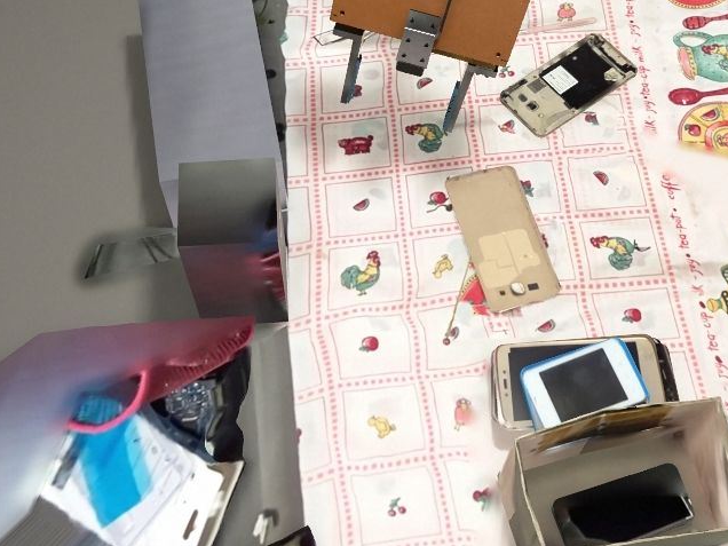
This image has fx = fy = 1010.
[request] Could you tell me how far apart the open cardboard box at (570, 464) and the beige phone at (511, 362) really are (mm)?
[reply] roughly 104 mm
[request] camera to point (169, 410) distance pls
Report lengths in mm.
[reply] roughly 919 mm
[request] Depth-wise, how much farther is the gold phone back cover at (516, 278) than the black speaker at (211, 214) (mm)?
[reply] roughly 165 mm
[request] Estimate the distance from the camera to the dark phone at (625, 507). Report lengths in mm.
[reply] roughly 910 mm
